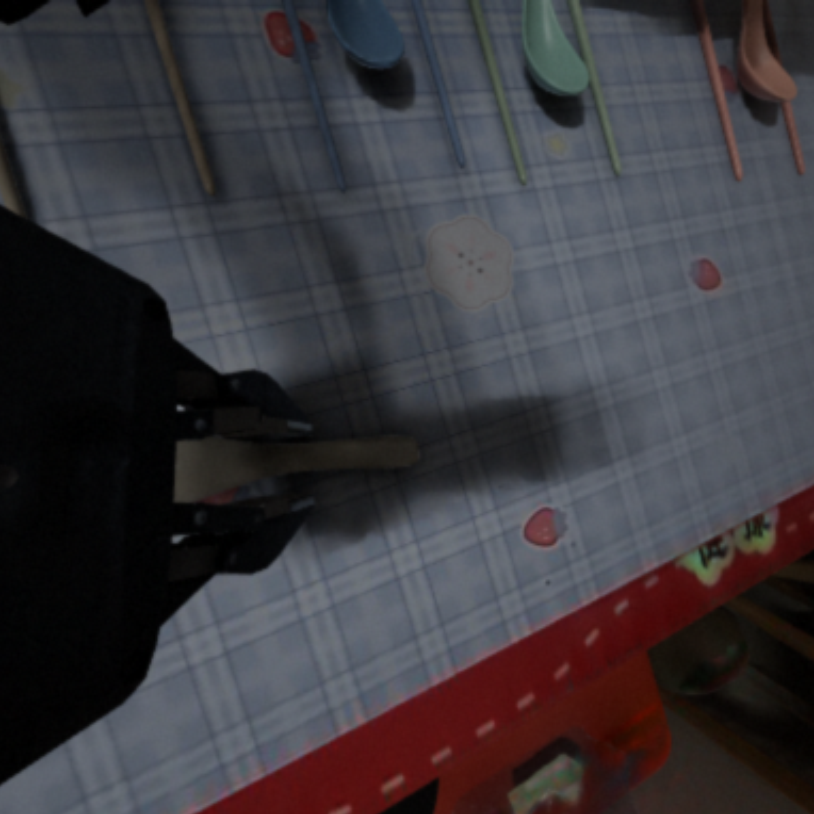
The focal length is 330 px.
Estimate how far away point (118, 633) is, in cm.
5.8
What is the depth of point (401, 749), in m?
0.181
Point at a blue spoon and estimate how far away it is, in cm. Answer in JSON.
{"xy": [350, 24], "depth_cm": 18.7}
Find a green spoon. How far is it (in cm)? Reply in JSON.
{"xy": [555, 62], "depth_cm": 21.8}
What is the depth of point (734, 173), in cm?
26.2
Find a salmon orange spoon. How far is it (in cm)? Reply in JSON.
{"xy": [757, 64], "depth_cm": 26.7}
